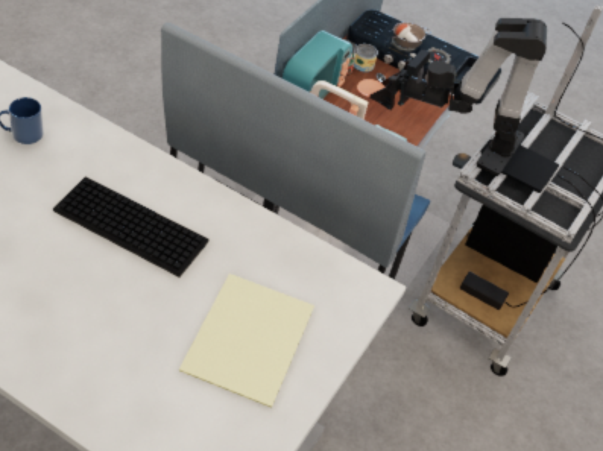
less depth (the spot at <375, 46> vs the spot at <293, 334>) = The spot at <293, 334>
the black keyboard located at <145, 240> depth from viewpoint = 7 feet
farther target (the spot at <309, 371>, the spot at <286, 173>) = The spot at <286, 173>
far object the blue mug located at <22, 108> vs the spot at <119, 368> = The blue mug located at <22, 108>
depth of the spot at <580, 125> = 9 feet
